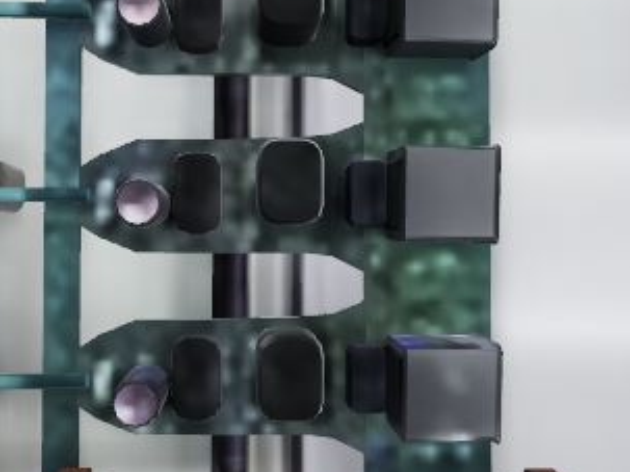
Camera distance of the green fixture board seen at [414, 38]?
Answer: Approx. 2.8 inches.
How far into the scene is pixel [504, 290], counting from the camera?
Answer: Approx. 4.9 inches.
how far pixel [504, 290] from the green fixture board seen at [414, 38]
Answer: Approx. 3.0 inches.
